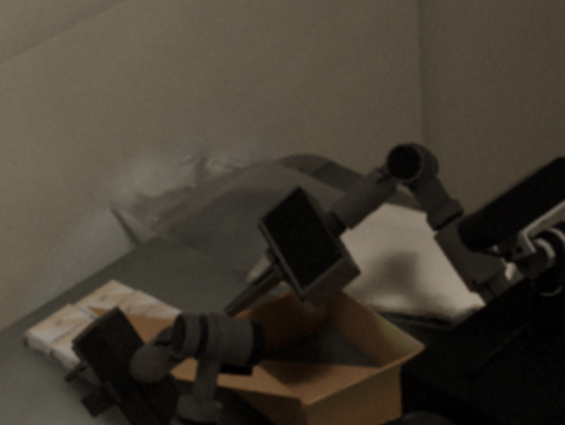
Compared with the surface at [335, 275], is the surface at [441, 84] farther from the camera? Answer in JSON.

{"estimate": true}

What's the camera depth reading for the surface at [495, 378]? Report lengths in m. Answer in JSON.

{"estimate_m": 2.05}

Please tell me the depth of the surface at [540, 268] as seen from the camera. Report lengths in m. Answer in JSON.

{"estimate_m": 2.01}

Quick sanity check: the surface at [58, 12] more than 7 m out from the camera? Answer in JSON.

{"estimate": false}

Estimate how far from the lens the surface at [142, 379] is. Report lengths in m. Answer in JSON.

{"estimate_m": 2.28}

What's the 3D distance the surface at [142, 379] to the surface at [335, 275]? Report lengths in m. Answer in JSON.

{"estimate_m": 0.37}

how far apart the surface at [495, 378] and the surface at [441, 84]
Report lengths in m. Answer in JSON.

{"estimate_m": 1.65}

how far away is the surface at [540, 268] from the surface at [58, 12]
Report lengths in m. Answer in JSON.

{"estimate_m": 1.11}

